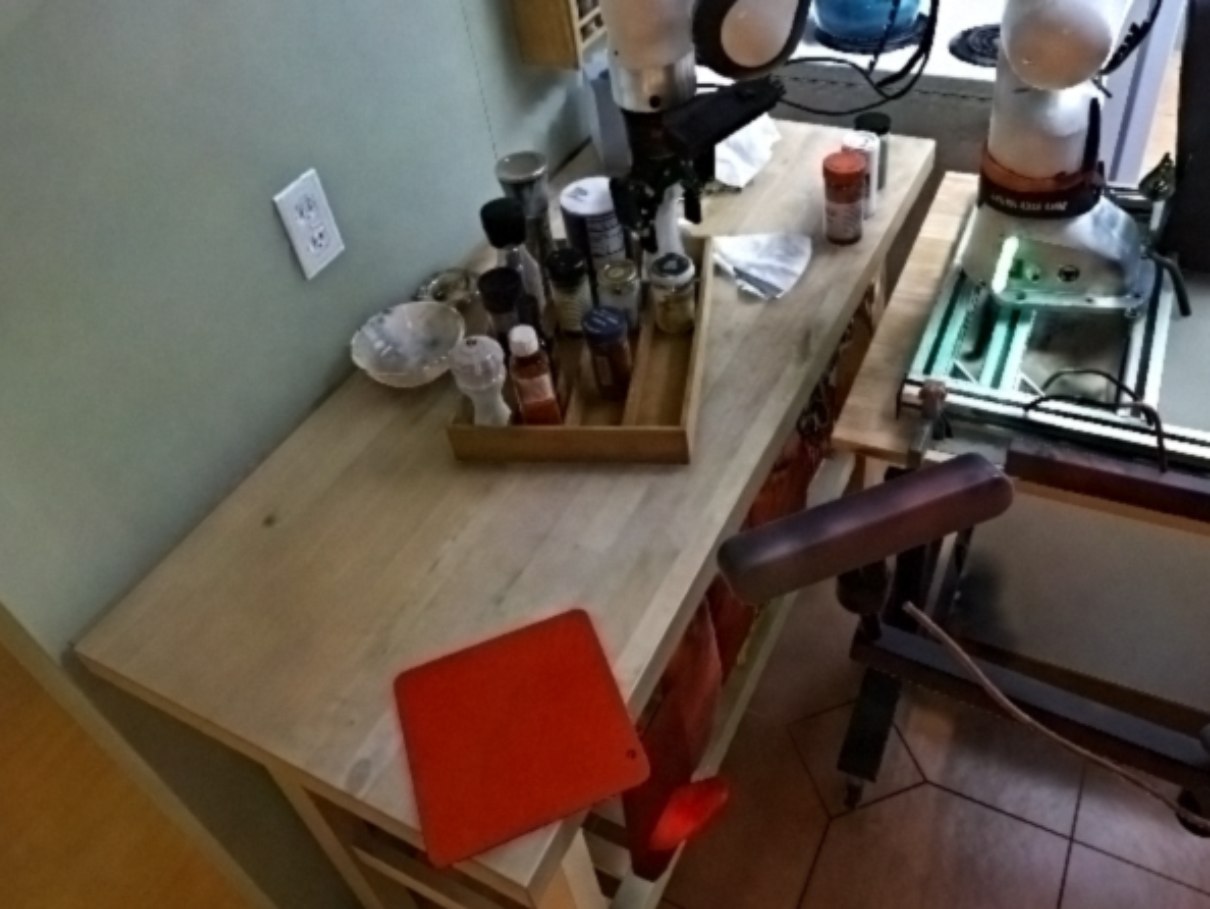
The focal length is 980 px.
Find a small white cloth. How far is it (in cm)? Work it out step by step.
Pixel: (766, 261)
Edge pixels: (721, 268), (808, 262)
Apparent size = √((808 - 721)² + (268 - 262)²) = 87 px
Physical size ≈ 11.5 cm
Distance = focal length · physical size / apparent size = 980 · 11.5 / 87 = 129.5 cm
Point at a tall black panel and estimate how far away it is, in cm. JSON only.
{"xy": [1208, 162], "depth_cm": 116.2}
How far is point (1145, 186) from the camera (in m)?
1.20
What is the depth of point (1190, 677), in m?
1.58
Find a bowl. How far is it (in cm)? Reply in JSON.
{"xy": [404, 333], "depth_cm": 124.6}
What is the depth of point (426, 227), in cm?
131.7
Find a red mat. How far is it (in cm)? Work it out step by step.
Pixel: (559, 720)
Edge pixels: (411, 774), (619, 691)
Apparent size = √((619 - 411)² + (774 - 691)²) = 224 px
Physical size ≈ 18.6 cm
Distance = focal length · physical size / apparent size = 980 · 18.6 / 224 = 81.4 cm
